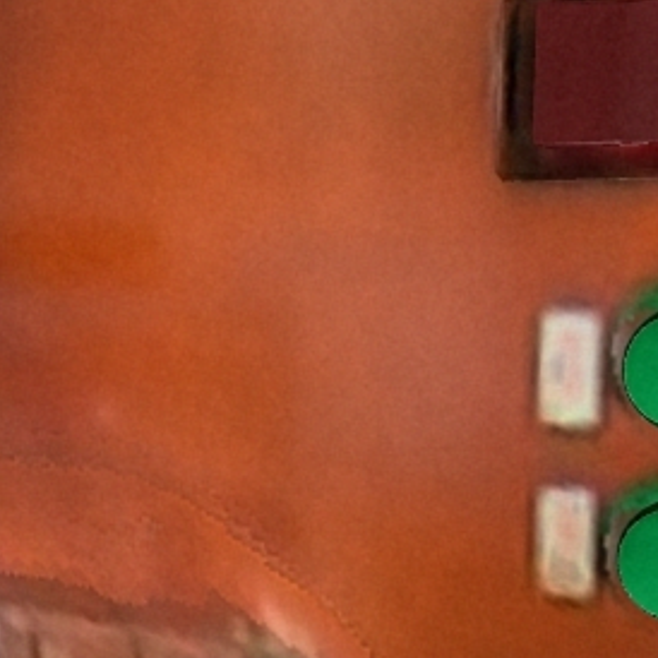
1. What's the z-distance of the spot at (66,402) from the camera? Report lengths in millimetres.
It's 227 millimetres away.
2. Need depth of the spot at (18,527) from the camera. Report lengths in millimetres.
234 millimetres or so.
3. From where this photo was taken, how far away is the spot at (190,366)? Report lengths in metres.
Roughly 0.213 metres from the viewpoint.
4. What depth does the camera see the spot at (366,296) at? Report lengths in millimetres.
It's 197 millimetres away.
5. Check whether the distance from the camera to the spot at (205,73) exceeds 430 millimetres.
No
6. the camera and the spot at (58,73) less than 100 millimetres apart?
No
